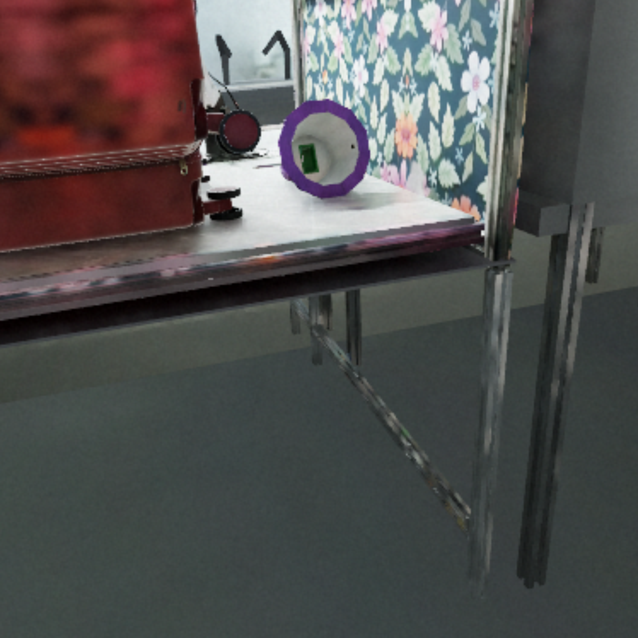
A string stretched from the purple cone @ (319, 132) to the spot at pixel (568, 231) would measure 46 cm.
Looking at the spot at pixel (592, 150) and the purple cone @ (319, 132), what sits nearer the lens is the spot at pixel (592, 150).
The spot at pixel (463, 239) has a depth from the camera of 89 cm.
